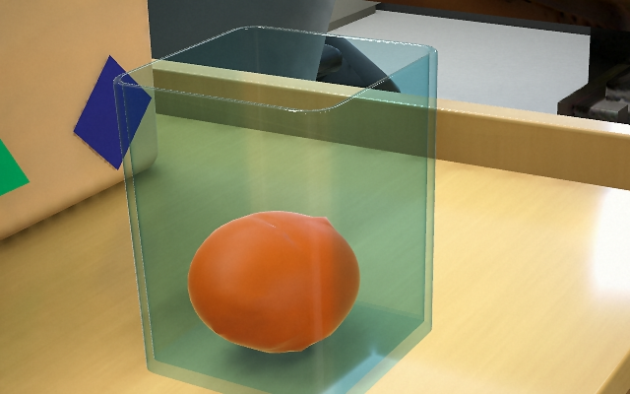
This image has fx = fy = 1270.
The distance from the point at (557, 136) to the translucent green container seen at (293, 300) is 0.175 meters.
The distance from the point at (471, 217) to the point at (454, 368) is 0.099 meters.
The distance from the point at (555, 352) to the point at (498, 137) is 0.135 meters.
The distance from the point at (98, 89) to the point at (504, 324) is 0.163 meters.
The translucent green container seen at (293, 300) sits 0.286 meters from the camera.
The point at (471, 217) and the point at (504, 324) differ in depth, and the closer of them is the point at (504, 324).
